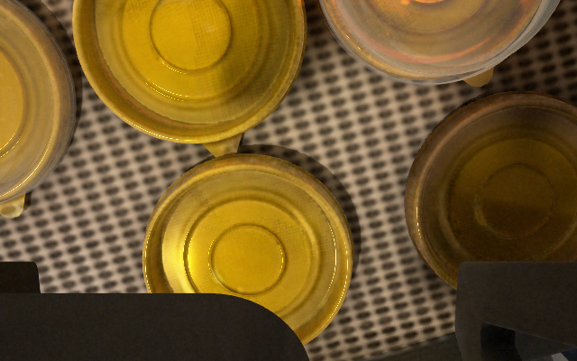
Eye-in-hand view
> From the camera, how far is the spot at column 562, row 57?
Looks like 187 mm.
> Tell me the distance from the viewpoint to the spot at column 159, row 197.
Looks like 198 mm.
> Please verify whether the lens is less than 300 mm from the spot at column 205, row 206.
Yes.
